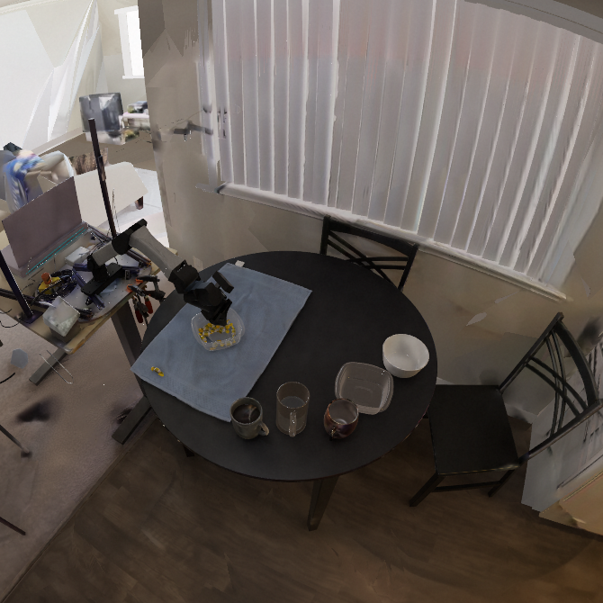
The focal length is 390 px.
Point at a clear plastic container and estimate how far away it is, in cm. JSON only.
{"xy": [231, 313], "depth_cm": 138.5}
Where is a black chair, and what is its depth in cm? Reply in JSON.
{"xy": [470, 443], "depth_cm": 139.7}
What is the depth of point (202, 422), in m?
1.12
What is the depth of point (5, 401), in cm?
195.5
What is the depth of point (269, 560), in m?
1.44
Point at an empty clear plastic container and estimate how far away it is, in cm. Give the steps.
Location: (369, 391)
Edges: (335, 378), (392, 397)
Size in pixels = √((392 - 335)² + (397 - 378)²) = 60 px
True size ≈ 18.3 cm
Distance = focal length · true size / size in pixels = 390 · 18.3 / 60 = 119.0 cm
